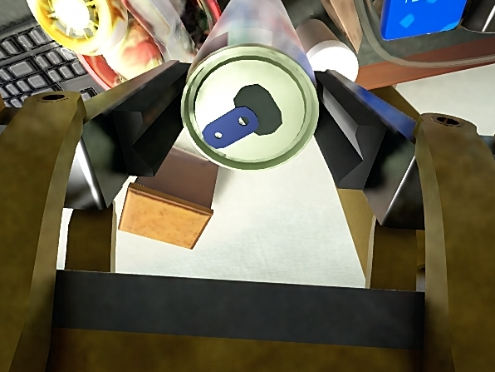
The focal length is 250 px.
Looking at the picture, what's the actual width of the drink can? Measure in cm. roughly 5.3 cm
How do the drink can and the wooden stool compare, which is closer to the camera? the drink can
